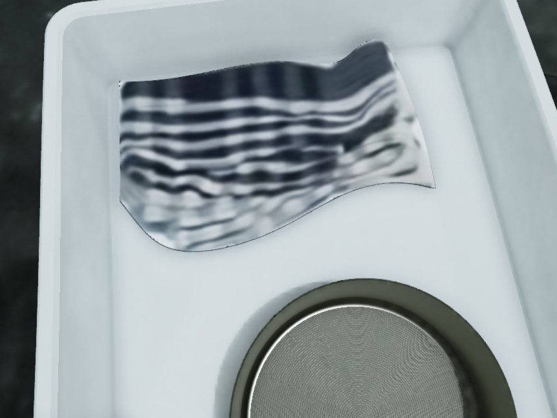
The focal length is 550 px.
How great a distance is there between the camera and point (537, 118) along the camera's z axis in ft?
0.853

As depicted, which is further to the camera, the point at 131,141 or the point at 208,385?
the point at 131,141

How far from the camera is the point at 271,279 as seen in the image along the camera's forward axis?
288mm

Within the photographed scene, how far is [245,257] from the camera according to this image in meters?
0.292

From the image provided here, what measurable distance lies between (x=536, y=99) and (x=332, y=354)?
15.8 cm

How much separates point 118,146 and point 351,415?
0.619 ft

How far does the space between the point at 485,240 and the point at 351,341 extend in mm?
90

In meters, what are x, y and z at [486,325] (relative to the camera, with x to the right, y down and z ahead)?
(0.104, 0.058, 0.279)

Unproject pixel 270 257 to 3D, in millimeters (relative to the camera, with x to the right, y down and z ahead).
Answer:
(-4, 25, 292)

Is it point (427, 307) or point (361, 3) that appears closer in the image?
point (427, 307)

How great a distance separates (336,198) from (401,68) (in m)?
0.093

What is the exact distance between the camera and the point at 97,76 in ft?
1.024

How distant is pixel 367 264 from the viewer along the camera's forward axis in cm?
29.0

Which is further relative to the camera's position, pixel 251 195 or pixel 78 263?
pixel 251 195

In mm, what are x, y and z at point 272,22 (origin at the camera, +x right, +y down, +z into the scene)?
(-3, -103, 301)

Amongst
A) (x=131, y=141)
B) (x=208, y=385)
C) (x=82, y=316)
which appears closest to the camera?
(x=82, y=316)

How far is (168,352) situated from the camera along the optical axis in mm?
278

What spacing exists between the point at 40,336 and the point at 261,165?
0.132m

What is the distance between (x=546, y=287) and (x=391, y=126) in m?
0.112

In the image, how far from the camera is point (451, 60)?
328 millimetres

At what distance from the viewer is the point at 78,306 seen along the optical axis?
0.250 m

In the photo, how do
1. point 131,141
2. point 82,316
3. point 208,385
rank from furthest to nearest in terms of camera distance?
1. point 131,141
2. point 208,385
3. point 82,316

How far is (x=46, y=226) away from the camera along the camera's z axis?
0.243 metres
